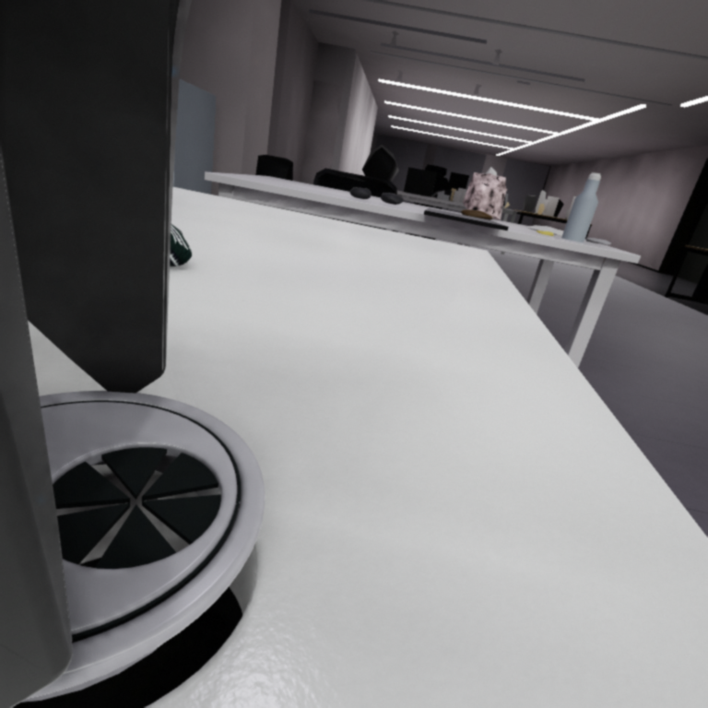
Between the spot at pixel (x=543, y=445) and the spot at pixel (x=149, y=169), the greater distance from the camera belongs to the spot at pixel (x=543, y=445).
The distance separating the spot at pixel (x=543, y=445) and the spot at pixel (x=105, y=473) is roughly 12.8cm.
From the lens, the spot at pixel (x=214, y=454) is about 8.5cm away.
The estimated depth of the spot at pixel (x=476, y=418) from the camera is 15.7cm.
